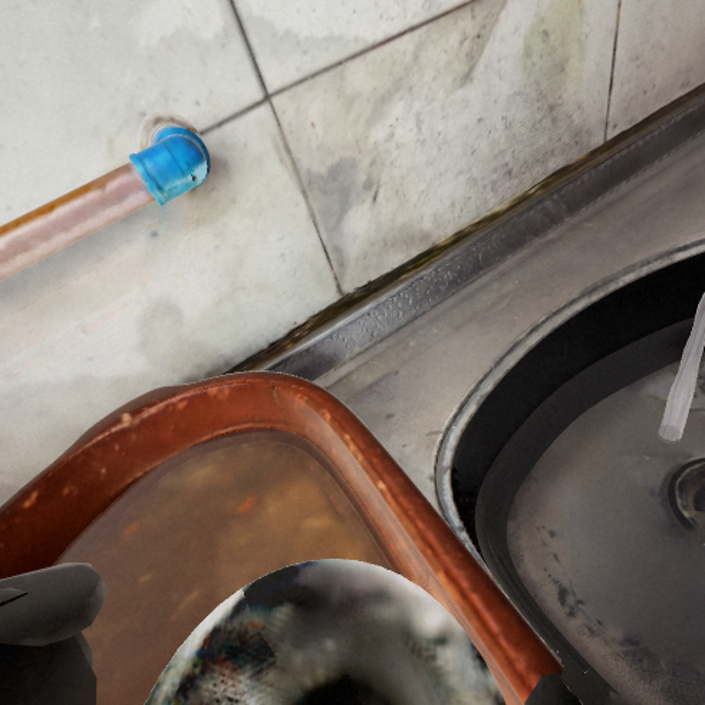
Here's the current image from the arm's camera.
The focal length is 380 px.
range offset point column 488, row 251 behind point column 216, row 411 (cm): 12.7
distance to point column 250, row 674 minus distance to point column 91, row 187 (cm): -16.8
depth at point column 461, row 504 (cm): 26.6
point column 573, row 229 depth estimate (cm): 43.4
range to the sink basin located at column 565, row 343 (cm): 35.4
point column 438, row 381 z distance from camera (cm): 32.7
